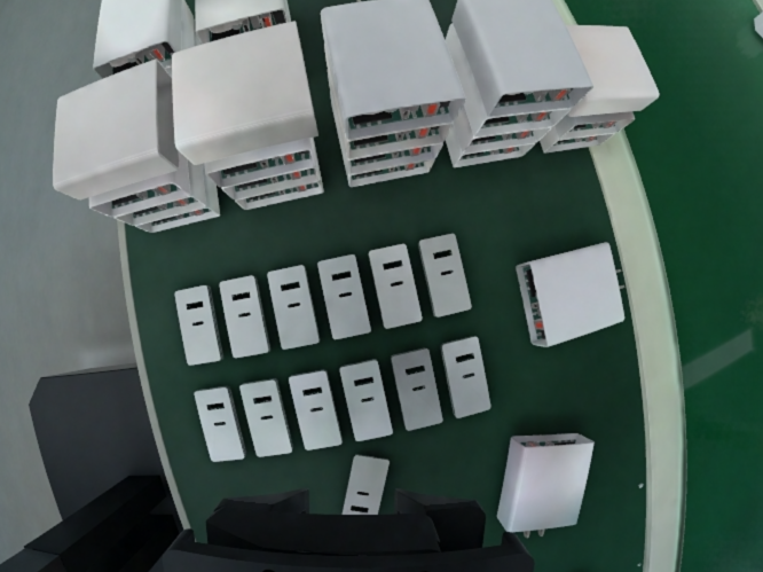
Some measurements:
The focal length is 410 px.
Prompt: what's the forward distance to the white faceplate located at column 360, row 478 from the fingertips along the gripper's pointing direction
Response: about 2 in

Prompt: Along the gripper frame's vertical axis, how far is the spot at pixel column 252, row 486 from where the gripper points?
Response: 1 in down

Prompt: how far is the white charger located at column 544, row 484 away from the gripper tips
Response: about 5 in

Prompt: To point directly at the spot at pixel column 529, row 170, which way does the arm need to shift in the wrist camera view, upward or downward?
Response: up

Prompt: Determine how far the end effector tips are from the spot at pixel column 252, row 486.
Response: about 4 in

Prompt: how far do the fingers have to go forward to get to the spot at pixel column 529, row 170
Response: about 3 in

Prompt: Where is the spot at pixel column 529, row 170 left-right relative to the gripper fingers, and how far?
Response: 5 in to the right

